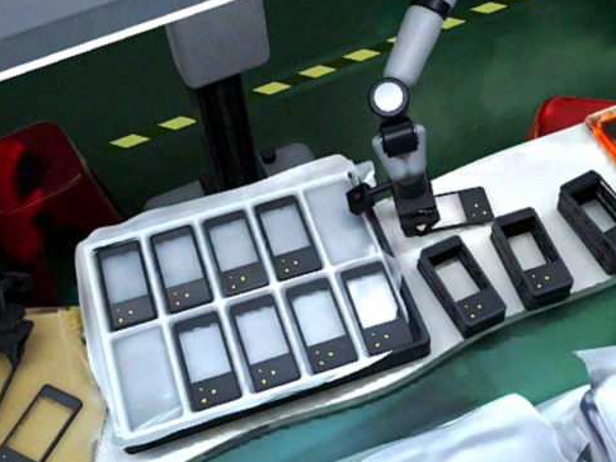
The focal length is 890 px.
How far from the camera would you say the red stool located at (24, 208) is, in m? Digits only.
2.02

Find the depth of the white compartment tray located at (161, 321). Measure in m. Digits only.
1.44

Taking point (62, 188) as the reference, how far behind it is point (360, 42) in depth, in m? Digits only.
0.79

Which has the lower depth value, point (300, 103) or point (187, 419)?
point (187, 419)

What's the z-distance of point (201, 339) from the camera, in m? Digits only.
1.43

Work out how far point (607, 90) is from the camera's viewpoint. Measure in m. Digits only.
2.66

the depth at point (360, 272), in m? Digits only.
1.47

